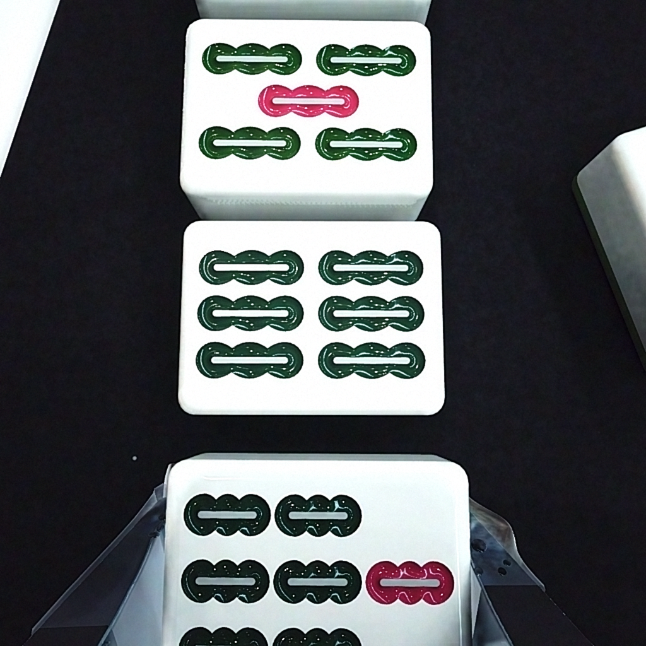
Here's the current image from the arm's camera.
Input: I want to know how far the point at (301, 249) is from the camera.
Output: Somewhere near 104 mm.
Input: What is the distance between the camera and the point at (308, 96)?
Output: 109 mm or so.
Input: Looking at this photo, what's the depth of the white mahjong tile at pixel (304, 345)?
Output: It's 102 mm away.
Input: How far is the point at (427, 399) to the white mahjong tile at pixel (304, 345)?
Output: That's roughly 22 mm.
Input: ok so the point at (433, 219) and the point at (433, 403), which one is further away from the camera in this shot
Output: The point at (433, 219), by depth.
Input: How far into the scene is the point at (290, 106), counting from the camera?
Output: Close to 108 mm.
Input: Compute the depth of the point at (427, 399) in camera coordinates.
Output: It's roughly 101 mm from the lens.
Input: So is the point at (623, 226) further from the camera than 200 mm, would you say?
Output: no
